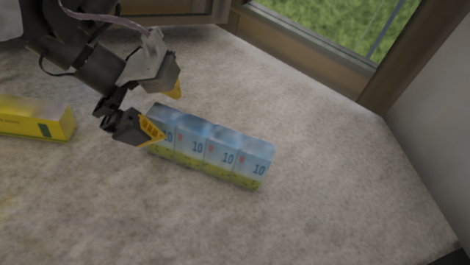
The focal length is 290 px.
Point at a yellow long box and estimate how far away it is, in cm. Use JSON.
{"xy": [41, 125], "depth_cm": 45.5}
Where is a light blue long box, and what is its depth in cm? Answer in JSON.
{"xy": [222, 149], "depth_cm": 44.0}
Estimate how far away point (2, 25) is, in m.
0.253
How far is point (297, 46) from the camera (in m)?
0.723
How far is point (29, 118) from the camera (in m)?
0.445
